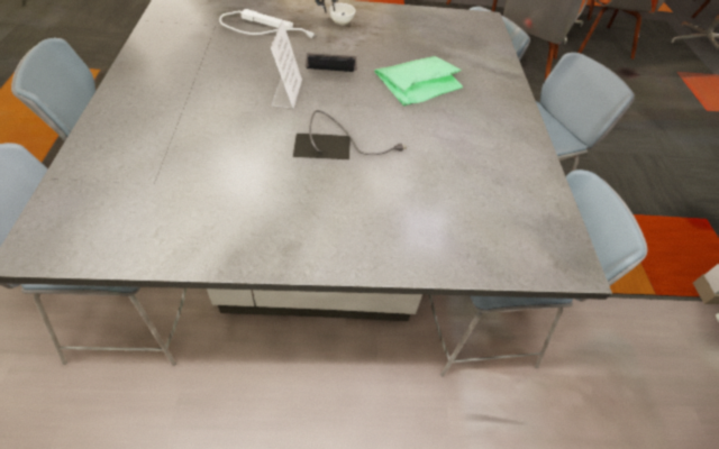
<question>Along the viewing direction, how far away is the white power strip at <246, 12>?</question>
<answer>Roughly 2.16 m.</answer>
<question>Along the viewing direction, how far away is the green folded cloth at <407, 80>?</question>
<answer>Roughly 1.91 m.</answer>
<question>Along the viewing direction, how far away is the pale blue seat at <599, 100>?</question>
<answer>Roughly 2.31 m.</answer>
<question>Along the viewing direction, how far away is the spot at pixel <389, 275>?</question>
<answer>Roughly 1.32 m.</answer>
